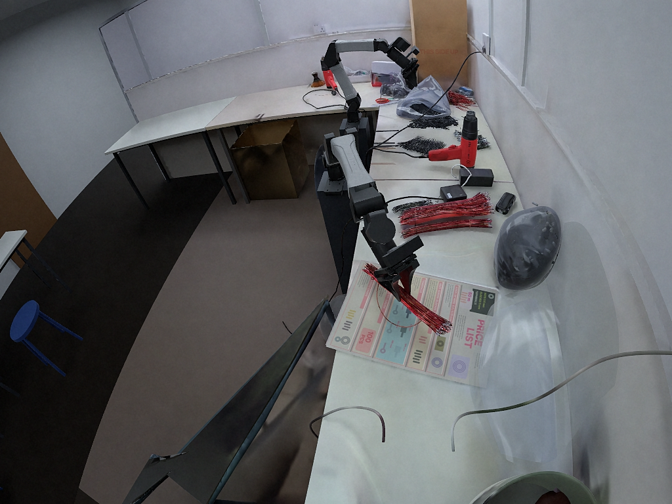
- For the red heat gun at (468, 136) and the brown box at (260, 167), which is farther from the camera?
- the brown box
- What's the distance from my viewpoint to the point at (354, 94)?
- 5ft
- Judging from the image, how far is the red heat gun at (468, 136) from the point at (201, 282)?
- 6ft
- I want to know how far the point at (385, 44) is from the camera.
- 4ft
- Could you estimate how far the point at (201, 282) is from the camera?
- 7ft
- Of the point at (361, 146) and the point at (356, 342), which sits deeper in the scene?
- the point at (361, 146)
